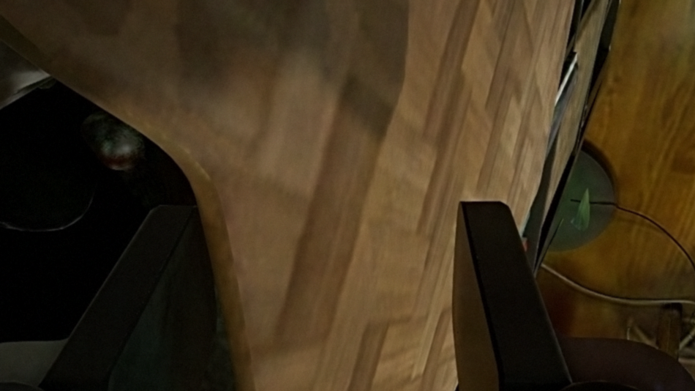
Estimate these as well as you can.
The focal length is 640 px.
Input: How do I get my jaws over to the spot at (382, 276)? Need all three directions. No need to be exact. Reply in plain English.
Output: To get to the spot at (382, 276): 1 cm right, 2 cm down and 2 cm forward.
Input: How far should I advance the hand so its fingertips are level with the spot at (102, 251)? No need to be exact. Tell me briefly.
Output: 11 cm along the approach axis.
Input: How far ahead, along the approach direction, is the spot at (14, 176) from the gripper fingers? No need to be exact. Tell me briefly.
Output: 9 cm or so.
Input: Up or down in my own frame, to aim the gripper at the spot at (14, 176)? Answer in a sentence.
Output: To aim directly at the spot at (14, 176), the end effector must shift, in its own frame, down.
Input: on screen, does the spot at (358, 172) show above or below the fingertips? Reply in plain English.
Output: In the image, the spot at (358, 172) is above the fingertips.
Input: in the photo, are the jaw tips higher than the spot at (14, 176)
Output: No.
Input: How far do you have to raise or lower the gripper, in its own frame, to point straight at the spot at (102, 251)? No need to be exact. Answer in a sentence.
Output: In the end effector's frame, the vertical correction needed to align with the spot at (102, 251) is 7 cm down.
